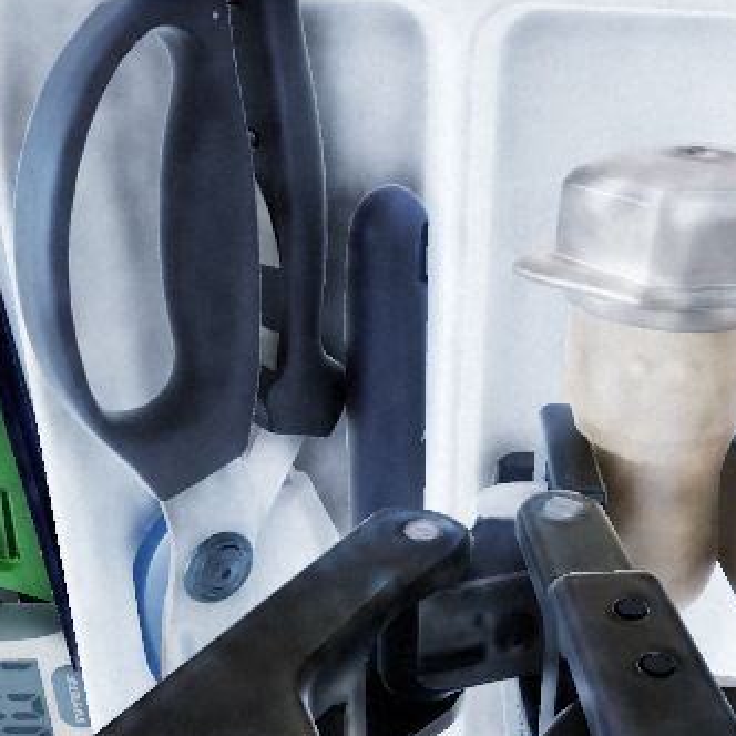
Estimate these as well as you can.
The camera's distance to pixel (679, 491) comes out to 6 inches.
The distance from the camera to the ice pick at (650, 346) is 5 inches.
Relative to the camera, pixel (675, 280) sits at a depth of 5 inches.
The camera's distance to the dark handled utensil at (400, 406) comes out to 9 inches.
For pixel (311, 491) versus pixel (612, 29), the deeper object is pixel (311, 491).
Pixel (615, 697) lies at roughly 3 inches from the camera.
